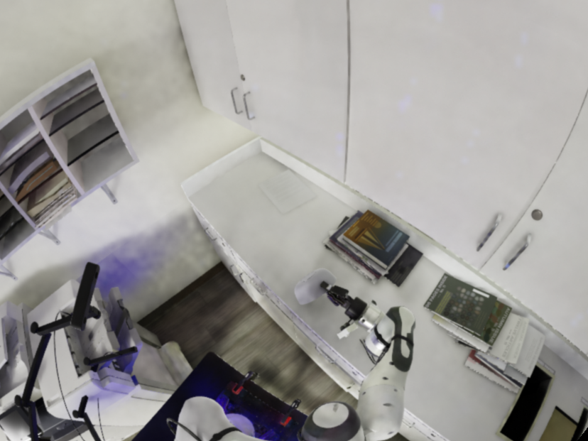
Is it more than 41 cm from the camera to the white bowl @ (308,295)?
Yes
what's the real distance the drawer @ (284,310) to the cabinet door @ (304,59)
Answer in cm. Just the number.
101.1
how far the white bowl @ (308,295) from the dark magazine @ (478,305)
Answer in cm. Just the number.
70.6
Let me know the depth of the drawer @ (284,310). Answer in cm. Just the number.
116.2
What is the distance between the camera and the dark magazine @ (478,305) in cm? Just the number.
85.0
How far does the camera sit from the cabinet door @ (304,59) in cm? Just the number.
55.3
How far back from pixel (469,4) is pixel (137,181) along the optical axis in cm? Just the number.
95.8
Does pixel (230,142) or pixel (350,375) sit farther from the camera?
pixel (230,142)
